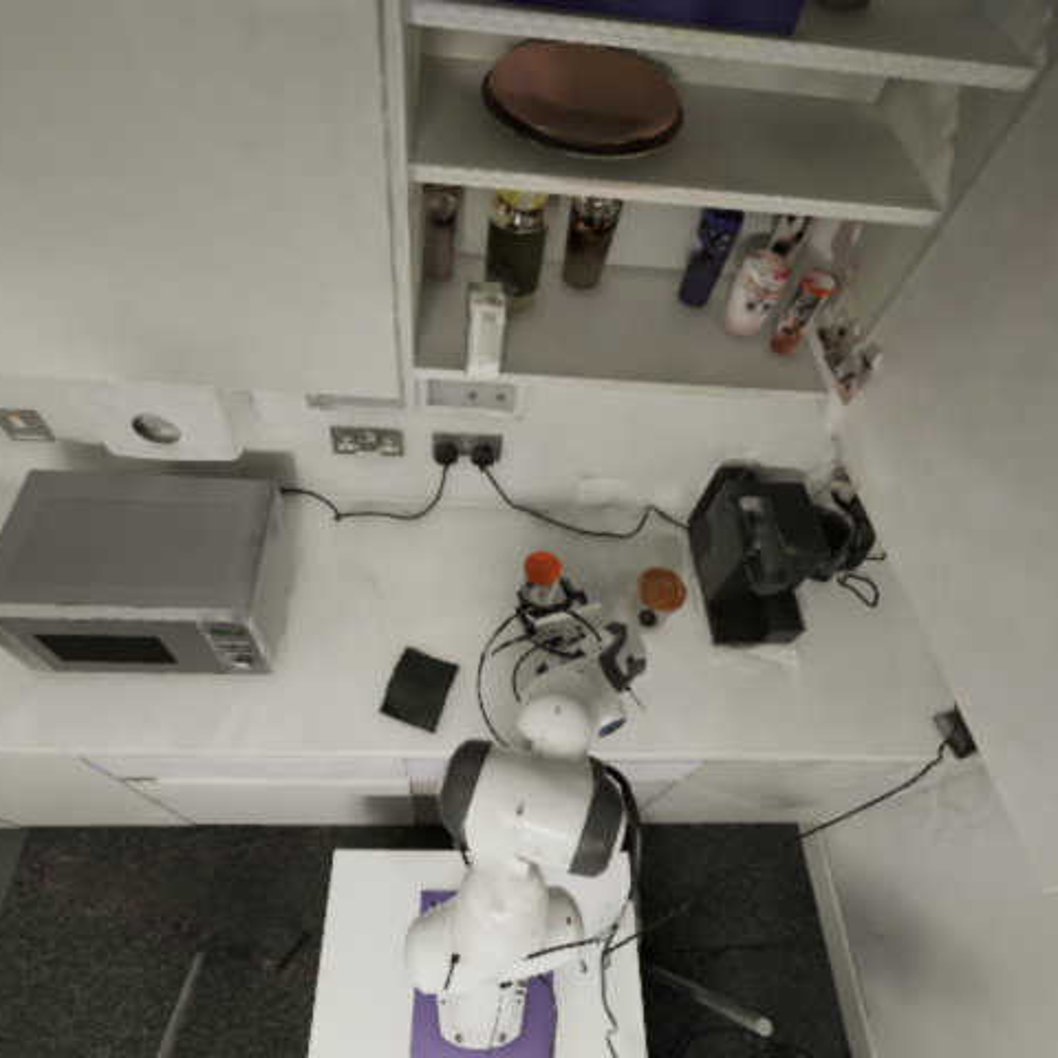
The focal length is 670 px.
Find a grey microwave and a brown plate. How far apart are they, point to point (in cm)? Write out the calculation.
Grey microwave: pixel (137, 541), depth ≈ 115.1 cm
Brown plate: pixel (543, 95), depth ≈ 73.8 cm
Offset in the image plane ≈ 84.3 cm
Depth offset = 115.1 - 73.8 = 41.3 cm
Straight-line distance = sqrt(offset in the image plane^2 + depth offset^2) = sqrt(84.3^2 + 41.3^2) = 93.9 cm
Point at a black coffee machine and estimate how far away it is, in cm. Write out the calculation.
Position in the image: (748, 598)
Edges: (759, 483), (759, 645)
Size in the image = 645 - 483 = 162 px
True size ≈ 34.9 cm
Depth = focal length * true size / size in the image = 670 * 34.9 / 162 = 144.3 cm
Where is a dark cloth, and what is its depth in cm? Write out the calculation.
Position in the image: (406, 702)
Edges: (405, 722), (430, 656)
Size in the image = sqrt((430 - 405)^2 + (722 - 656)^2) = 71 px
True size ≈ 13.8 cm
Depth = focal length * true size / size in the image = 670 * 13.8 / 71 = 130.2 cm
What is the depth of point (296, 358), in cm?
81.5
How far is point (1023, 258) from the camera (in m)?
0.611
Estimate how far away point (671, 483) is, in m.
1.524
